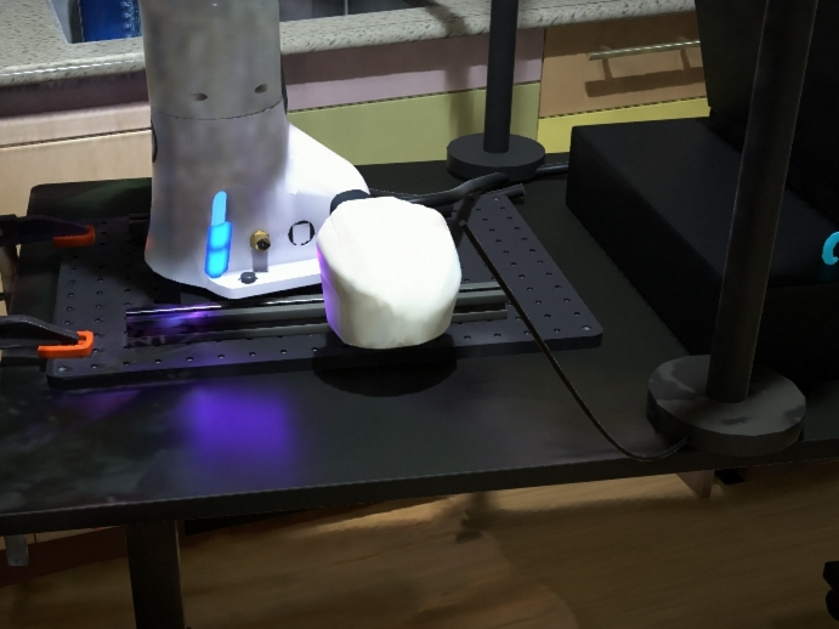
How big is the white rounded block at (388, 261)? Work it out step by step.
Real span ≈ 11.3 cm
Edge pixels: (379, 197), (401, 347)
Span in pixels = √((401 − 379)² + (347 − 197)²) = 152 px
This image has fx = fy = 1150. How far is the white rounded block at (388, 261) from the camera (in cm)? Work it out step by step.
Depth = focal length × real span ÷ span in pixels = 1150 × 11.3 ÷ 152 = 85.5 cm
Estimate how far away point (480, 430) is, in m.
0.848
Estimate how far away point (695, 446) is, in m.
0.813
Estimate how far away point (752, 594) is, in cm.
180.3
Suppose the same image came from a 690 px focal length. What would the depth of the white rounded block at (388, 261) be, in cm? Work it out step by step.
Depth = focal length × real span ÷ span in pixels = 690 × 11.3 ÷ 152 = 51.3 cm
